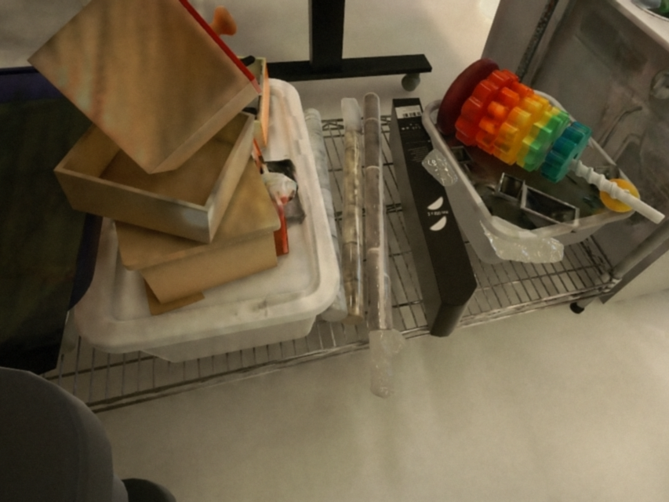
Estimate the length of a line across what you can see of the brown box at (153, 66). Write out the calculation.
Physical span: about 14.7 cm
Edge pixels: (93, 122), (219, 6)
Apparent span = sqrt((219 - 93)^2 + (122 - 6)^2) = 171 px
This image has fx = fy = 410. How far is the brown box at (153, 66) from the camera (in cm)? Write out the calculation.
Depth = focal length * physical span / apparent span = 410 * 14.7 / 171 = 35.2 cm
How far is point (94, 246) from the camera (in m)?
0.415
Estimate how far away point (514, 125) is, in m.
0.677
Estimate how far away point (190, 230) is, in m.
0.391
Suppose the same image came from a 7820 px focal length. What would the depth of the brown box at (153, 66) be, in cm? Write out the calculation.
Depth = focal length * physical span / apparent span = 7820 * 14.7 / 171 = 672.2 cm
